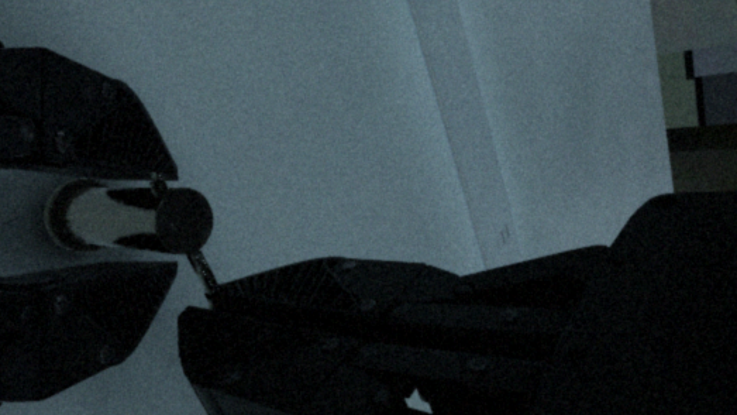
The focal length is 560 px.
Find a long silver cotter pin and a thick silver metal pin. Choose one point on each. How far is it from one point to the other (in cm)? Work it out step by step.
Long silver cotter pin: at (199, 260), depth ≈ 17.1 cm
Thick silver metal pin: at (152, 220), depth ≈ 15.6 cm
Gap in the image plane ≈ 1.5 cm
Depth gap = 17.1 - 15.6 = 1.5 cm
Distance = sqrt(gap in the image plane^2 + depth gap^2) = sqrt(1.5^2 + 1.5^2) = 2.1 cm
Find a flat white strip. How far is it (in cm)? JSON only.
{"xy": [426, 2], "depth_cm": 37.0}
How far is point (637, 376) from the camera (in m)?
0.075
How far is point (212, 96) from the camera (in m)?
0.247
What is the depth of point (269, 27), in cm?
27.2
